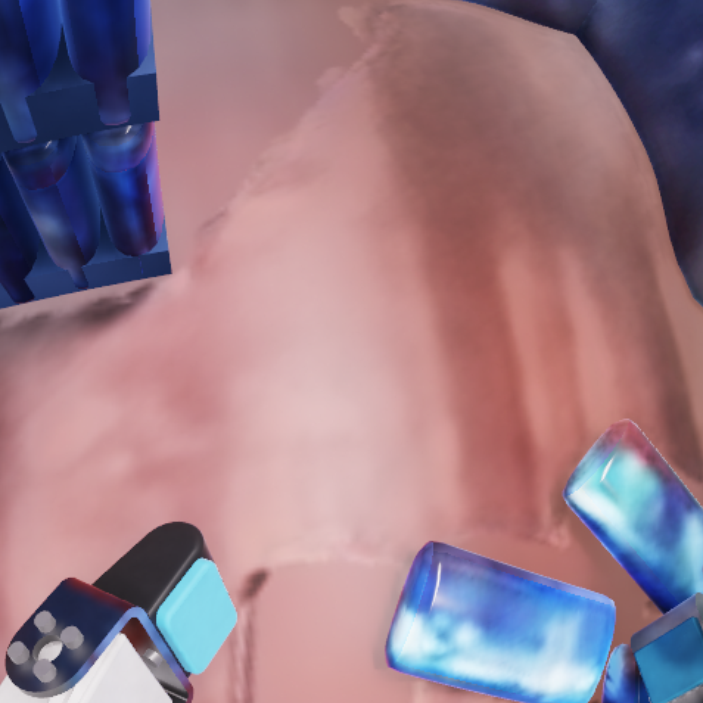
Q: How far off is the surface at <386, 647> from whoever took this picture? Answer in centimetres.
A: Approximately 13.5 cm.
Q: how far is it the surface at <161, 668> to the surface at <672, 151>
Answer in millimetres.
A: Approximately 269 mm.
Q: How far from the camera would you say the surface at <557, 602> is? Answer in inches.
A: Approximately 5.5 in.
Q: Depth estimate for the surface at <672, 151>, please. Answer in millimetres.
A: Approximately 223 mm.
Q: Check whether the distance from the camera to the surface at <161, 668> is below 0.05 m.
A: No.
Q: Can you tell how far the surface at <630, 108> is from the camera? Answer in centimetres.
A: Approximately 24.4 cm.
